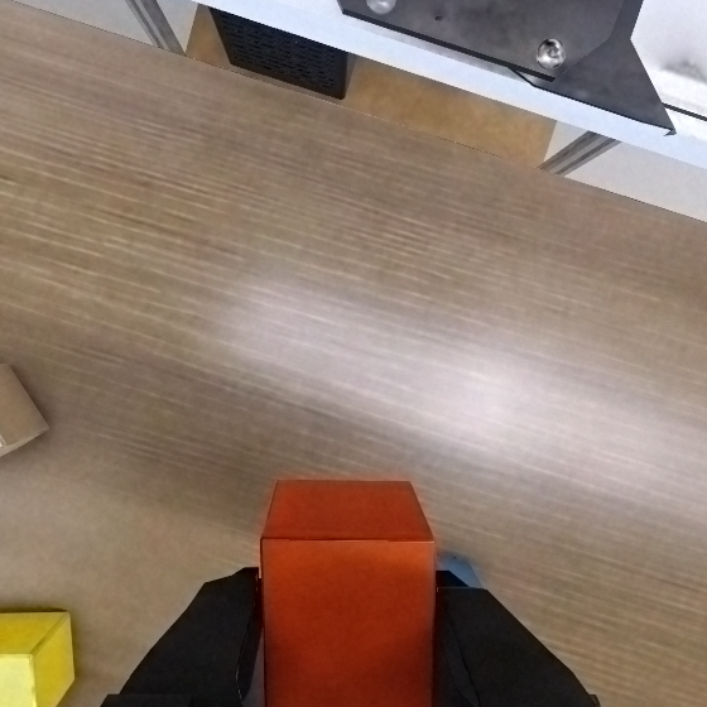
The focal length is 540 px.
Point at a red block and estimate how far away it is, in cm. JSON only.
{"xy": [351, 539], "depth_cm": 8.9}
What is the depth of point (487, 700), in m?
0.07
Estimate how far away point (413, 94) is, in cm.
71.5
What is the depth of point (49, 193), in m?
0.20
